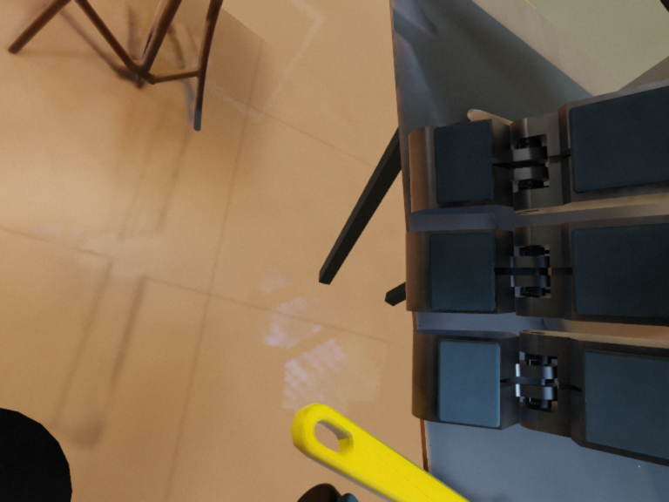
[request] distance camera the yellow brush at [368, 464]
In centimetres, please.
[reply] 12.6
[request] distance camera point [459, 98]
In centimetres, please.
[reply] 29.5
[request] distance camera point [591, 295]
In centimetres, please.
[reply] 10.7
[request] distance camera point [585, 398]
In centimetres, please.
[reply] 10.4
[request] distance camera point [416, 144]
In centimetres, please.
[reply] 12.6
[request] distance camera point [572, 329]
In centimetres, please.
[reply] 21.6
